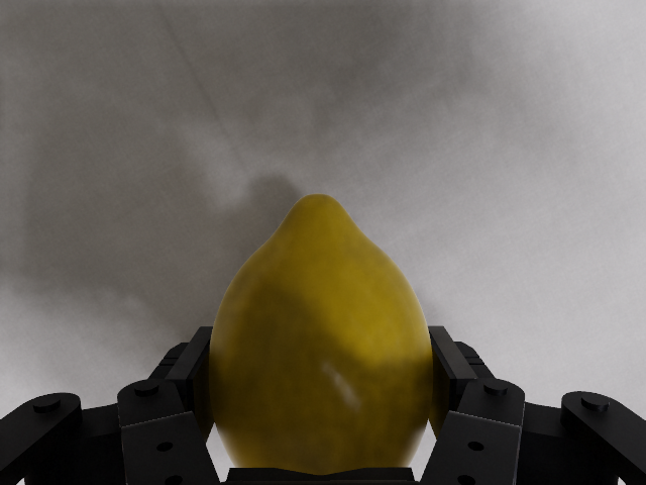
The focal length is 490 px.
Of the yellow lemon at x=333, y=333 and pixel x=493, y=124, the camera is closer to the yellow lemon at x=333, y=333.
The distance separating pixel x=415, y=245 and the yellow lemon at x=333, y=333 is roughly 9 centimeters.
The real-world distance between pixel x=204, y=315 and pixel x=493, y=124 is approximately 13 centimeters.
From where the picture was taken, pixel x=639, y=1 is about 17 centimeters away.
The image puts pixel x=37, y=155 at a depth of 19 centimeters.
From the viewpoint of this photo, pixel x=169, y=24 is 18 centimeters away.
